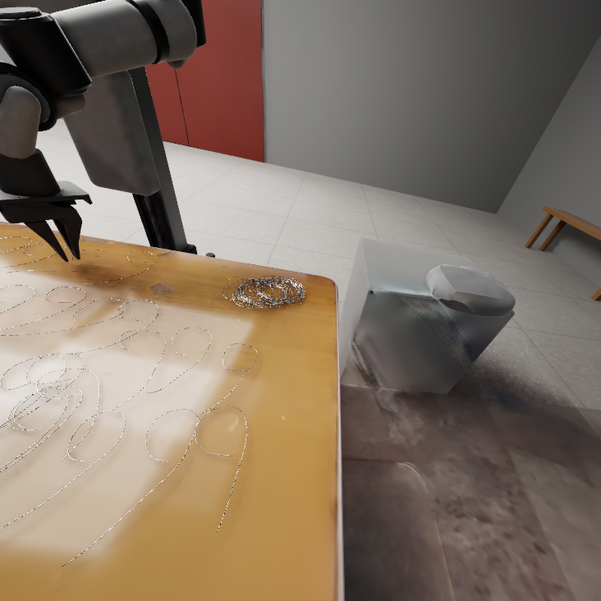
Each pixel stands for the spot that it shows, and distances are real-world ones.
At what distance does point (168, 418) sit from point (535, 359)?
178.7cm

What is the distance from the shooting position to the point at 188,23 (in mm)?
527

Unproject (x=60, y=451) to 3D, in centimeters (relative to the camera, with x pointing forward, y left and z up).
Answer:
(24.7, 21.2, -14.8)

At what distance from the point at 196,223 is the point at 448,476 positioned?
2255 mm

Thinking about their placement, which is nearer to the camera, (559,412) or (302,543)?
(302,543)

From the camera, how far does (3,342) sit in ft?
1.167

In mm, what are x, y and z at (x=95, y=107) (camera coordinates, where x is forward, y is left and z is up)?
(850, 488, 454)

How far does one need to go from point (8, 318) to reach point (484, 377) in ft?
4.949

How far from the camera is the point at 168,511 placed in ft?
0.666

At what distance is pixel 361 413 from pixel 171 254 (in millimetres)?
785

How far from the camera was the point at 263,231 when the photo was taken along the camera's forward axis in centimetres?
221.1

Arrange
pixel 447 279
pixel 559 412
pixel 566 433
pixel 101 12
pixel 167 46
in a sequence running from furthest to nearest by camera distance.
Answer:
1. pixel 559 412
2. pixel 566 433
3. pixel 447 279
4. pixel 167 46
5. pixel 101 12

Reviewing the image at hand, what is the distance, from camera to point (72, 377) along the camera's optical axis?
317 millimetres

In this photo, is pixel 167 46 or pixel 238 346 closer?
pixel 238 346

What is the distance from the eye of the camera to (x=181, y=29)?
52.1cm

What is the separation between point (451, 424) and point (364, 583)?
0.621 meters

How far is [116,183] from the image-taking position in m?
0.947

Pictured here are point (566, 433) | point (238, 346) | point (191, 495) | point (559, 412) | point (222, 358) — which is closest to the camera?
point (191, 495)

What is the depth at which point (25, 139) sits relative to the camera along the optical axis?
40.3 centimetres

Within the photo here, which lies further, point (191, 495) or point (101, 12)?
point (101, 12)

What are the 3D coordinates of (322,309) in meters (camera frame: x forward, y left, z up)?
(0.455, -0.053, -0.031)

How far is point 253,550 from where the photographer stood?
0.578 feet

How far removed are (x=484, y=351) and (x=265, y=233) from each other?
1791 millimetres
